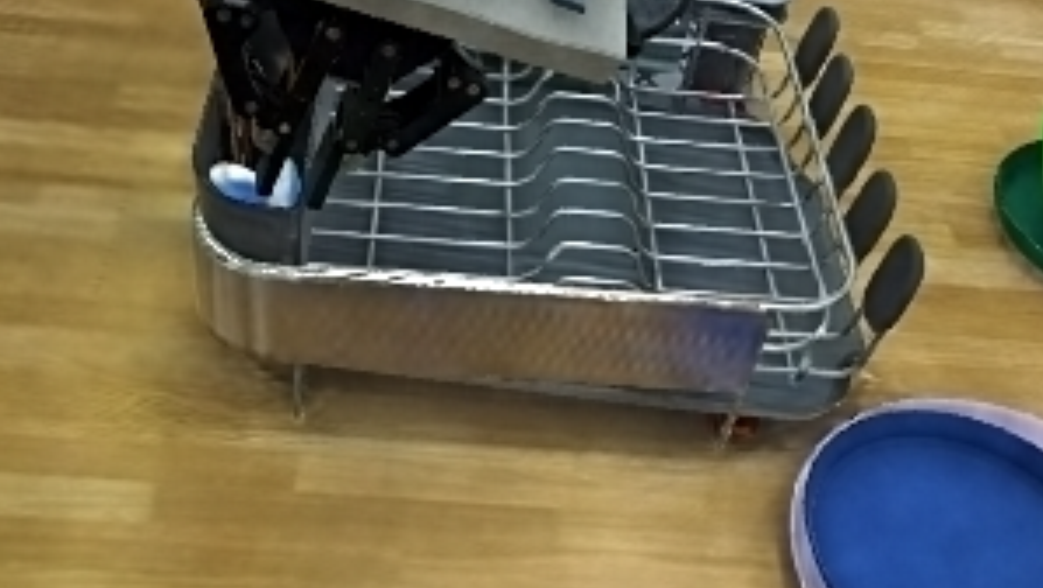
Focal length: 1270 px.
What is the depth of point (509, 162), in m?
0.84
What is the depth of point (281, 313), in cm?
65.6
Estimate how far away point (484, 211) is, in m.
0.80
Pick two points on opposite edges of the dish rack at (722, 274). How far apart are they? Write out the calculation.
Actual span ≈ 39.8 cm
Edges: (207, 331), (891, 177)
Span in pixels = √((891 - 207)² + (331 - 177)²) = 701 px
